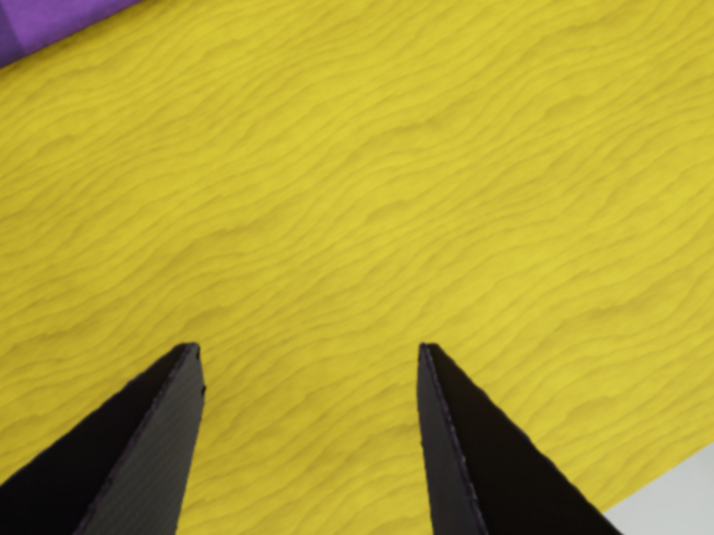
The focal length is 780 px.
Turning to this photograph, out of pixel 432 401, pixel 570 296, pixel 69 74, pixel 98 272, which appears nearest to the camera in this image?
pixel 432 401

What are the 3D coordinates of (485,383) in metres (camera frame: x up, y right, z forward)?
(-0.033, 0.036, 0.220)

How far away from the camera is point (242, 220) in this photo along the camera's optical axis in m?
0.243

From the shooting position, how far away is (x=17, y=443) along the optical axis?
0.765 feet

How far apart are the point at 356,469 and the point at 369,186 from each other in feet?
0.279

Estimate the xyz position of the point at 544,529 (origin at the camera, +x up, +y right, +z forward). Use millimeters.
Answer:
(-27, 19, 79)

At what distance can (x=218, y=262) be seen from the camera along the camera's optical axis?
0.240m

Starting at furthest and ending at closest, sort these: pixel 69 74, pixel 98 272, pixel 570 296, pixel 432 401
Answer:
pixel 69 74 → pixel 98 272 → pixel 570 296 → pixel 432 401

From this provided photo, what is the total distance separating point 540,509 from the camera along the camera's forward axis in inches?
3.24

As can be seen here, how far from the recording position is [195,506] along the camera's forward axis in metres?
0.222

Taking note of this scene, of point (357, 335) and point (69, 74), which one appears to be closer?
point (357, 335)

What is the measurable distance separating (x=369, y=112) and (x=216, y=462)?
0.384ft

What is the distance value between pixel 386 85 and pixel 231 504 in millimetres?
137

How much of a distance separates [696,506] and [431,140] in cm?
17.9

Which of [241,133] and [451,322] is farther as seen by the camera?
[241,133]

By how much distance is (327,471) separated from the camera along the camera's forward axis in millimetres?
219

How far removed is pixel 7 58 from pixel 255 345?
0.132 metres

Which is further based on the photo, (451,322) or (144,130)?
(144,130)

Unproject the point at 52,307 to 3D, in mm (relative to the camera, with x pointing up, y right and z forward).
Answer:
(-12, -96, 243)

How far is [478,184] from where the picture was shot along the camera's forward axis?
236 millimetres

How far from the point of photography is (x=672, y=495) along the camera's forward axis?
0.301 metres

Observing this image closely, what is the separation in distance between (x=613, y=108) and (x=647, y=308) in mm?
63

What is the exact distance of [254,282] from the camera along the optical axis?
0.778 feet
